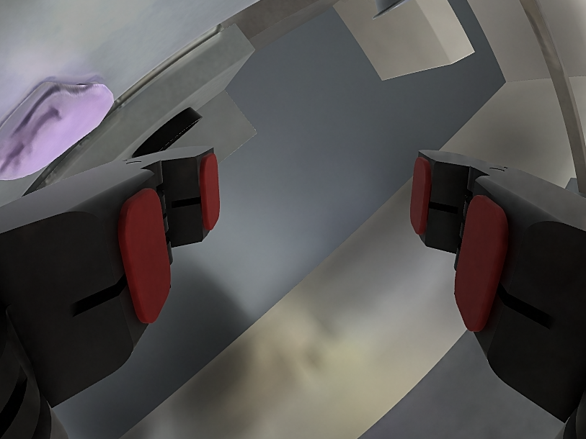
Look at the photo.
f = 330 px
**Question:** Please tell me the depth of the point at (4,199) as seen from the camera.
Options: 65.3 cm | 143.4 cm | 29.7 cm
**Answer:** 29.7 cm

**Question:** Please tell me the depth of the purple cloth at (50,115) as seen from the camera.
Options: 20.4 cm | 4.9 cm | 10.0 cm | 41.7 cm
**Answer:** 20.4 cm

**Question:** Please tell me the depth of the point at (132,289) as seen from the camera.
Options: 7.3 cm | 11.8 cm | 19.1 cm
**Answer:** 7.3 cm

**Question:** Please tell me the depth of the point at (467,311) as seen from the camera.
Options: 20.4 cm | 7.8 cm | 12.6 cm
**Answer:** 7.8 cm

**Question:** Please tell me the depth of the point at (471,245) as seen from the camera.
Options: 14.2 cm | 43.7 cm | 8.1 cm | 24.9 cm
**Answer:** 8.1 cm

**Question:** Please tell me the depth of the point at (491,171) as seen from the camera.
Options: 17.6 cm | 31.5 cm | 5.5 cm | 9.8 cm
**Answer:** 9.8 cm

